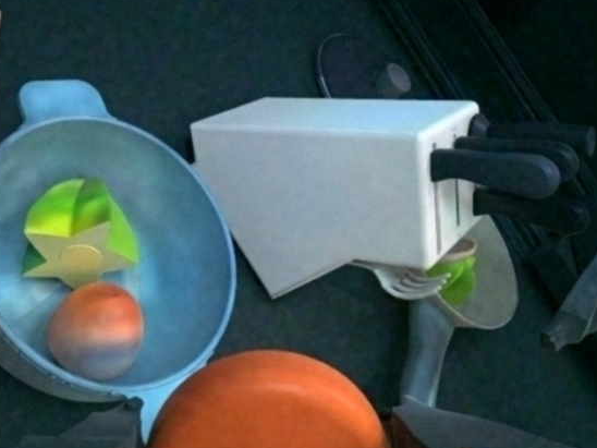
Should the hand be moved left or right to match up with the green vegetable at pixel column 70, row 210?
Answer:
left
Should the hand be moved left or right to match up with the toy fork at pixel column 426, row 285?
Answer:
right
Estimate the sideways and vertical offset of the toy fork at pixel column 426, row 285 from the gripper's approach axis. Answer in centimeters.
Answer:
9.1 cm right, 5.4 cm down
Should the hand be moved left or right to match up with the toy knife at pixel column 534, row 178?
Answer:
right
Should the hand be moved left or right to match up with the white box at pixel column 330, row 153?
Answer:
right
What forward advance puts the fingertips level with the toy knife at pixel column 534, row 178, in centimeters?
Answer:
16.1 cm
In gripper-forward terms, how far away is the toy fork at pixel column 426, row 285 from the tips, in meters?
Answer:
0.208 m
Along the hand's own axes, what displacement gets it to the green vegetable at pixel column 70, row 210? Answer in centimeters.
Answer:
7.4 cm left, 1.0 cm down, 18.1 cm forward
